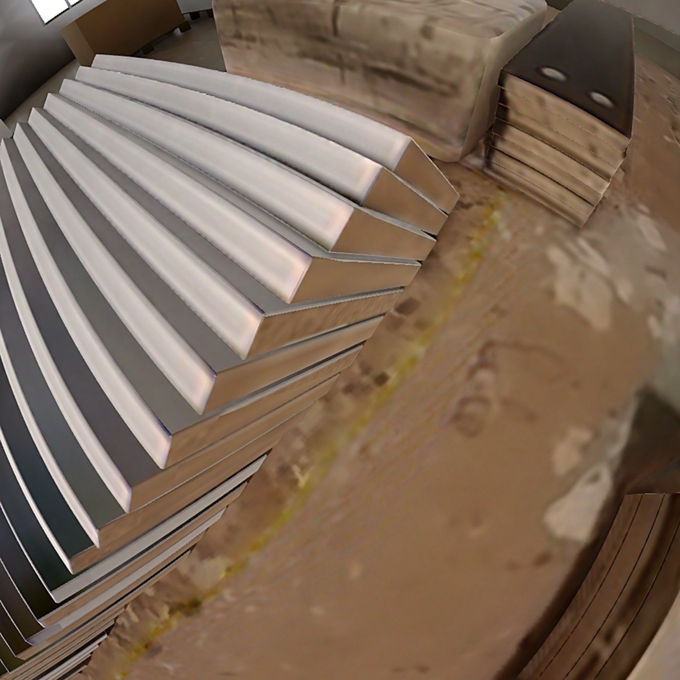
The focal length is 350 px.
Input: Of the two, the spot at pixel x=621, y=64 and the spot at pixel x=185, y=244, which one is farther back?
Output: spot at pixel x=621, y=64
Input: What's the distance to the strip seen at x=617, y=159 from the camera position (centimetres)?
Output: 12.9
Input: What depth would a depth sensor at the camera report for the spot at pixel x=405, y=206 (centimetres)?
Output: 12.3
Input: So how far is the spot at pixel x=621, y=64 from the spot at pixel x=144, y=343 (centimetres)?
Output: 35.1
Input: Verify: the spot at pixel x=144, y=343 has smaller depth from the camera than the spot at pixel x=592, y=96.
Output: yes
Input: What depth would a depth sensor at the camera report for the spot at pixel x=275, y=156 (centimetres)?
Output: 10.4
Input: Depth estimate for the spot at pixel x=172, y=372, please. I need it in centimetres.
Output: 8.0
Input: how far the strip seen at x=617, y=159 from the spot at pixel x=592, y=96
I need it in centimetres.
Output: 4.0
